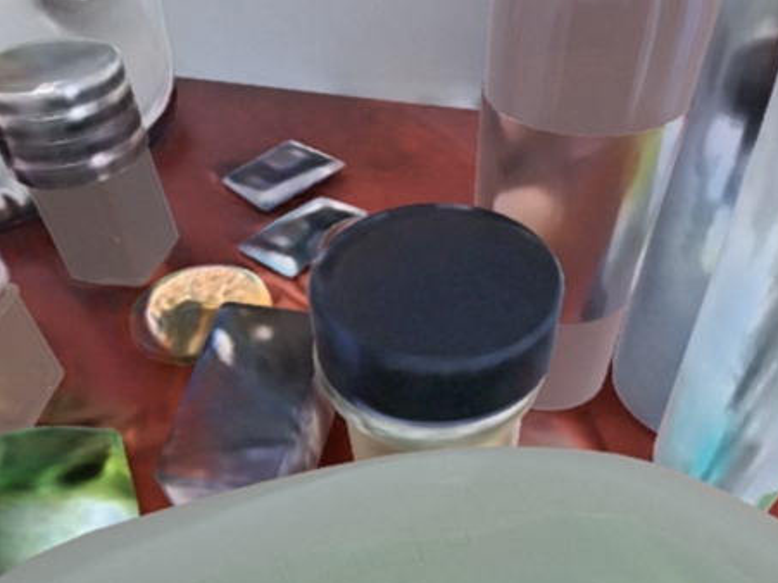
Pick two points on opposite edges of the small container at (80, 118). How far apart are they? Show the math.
True size: about 5.6 cm
Edge pixels: (27, 188), (146, 129)
Size in the image = sqrt((146 - 27)^2 + (188 - 129)^2) = 133 px
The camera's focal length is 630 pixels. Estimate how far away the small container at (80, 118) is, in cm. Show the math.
Depth = focal length * true size / size in the image = 630 * 5.6 / 133 = 26.5 cm
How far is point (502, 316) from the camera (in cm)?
14.4
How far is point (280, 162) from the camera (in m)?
0.388
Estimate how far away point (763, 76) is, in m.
0.159
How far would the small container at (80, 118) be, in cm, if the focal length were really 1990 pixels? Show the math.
Depth = focal length * true size / size in the image = 1990 * 5.6 / 133 = 83.8 cm
